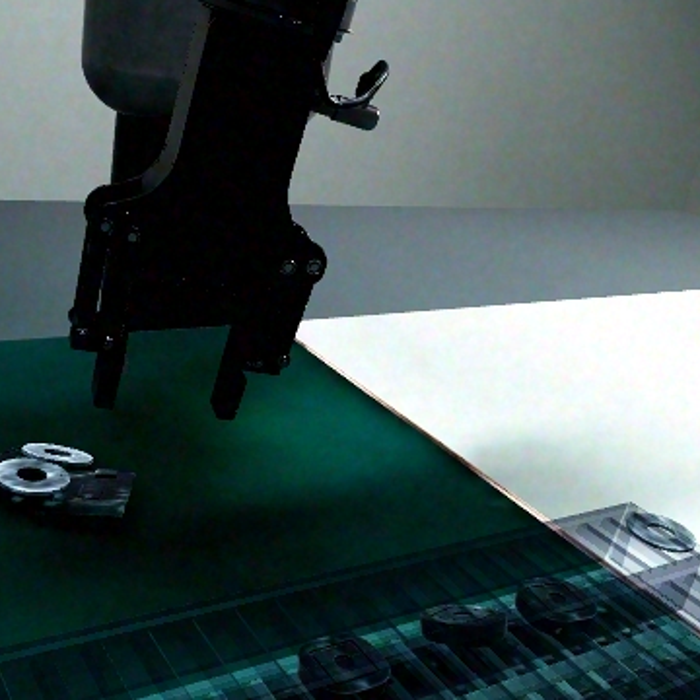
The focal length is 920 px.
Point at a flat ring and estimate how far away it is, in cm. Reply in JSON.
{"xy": [43, 450], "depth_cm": 44.9}
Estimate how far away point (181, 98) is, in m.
0.33
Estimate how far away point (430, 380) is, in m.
0.62
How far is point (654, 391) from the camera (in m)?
0.67
